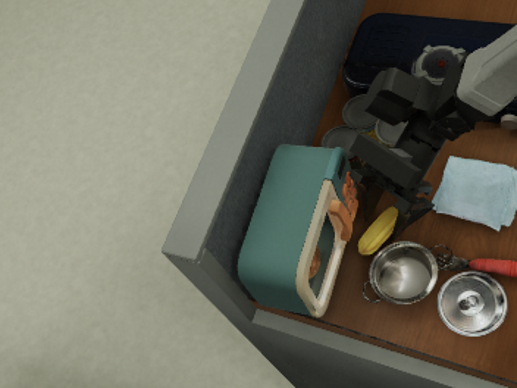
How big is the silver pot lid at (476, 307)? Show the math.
Real size ≈ 9.4 cm
Opposite edges: (448, 279), (496, 327)
Apparent size = √((496 - 448)² + (327 - 279)²) = 68 px
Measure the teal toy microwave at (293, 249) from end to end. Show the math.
Real size ≈ 23.5 cm
Opposite edges: (274, 308), (326, 148)
Apparent size = √((326 - 274)² + (308 - 148)²) = 168 px
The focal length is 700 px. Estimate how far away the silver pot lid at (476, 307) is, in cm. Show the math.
Depth = focal length × real size / apparent size = 700 × 9.4 / 68 = 96.8 cm
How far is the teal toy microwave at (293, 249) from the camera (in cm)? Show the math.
Depth = focal length × real size / apparent size = 700 × 23.5 / 168 = 97.9 cm
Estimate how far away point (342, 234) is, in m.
1.027
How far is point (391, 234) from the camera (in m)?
1.051
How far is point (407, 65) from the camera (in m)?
1.119
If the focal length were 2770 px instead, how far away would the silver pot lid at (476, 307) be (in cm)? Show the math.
Depth = focal length × real size / apparent size = 2770 × 9.4 / 68 = 382.9 cm
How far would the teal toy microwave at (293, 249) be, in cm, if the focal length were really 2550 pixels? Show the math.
Depth = focal length × real size / apparent size = 2550 × 23.5 / 168 = 356.7 cm
